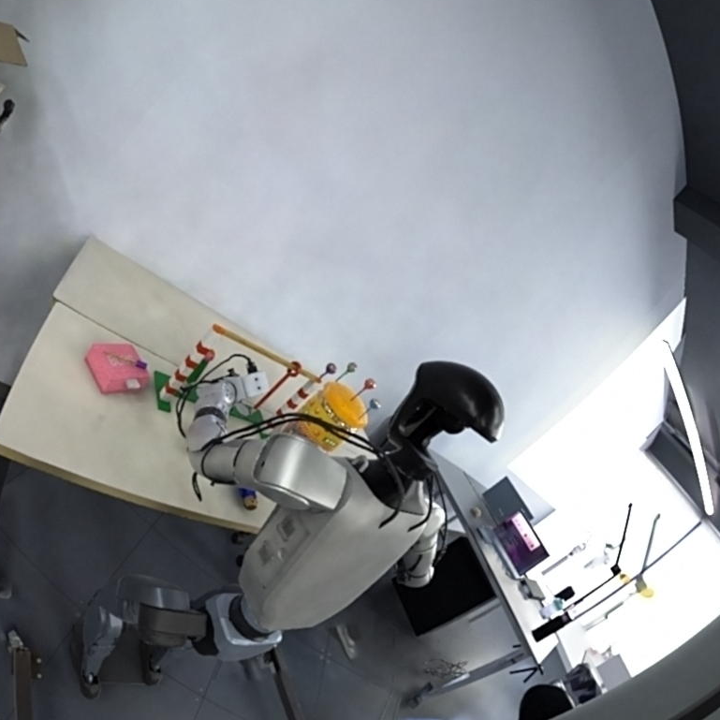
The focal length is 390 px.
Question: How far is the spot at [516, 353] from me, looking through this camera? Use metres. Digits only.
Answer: 2.098

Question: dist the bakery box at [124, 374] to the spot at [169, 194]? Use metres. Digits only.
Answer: 0.638

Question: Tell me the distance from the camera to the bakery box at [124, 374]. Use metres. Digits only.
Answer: 0.628

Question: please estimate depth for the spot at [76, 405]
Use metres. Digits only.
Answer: 0.535

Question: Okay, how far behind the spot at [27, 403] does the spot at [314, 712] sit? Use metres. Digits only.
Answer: 0.666

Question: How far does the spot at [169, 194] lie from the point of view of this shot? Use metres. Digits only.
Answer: 0.977

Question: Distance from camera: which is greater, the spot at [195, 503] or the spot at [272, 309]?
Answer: spot at [272, 309]

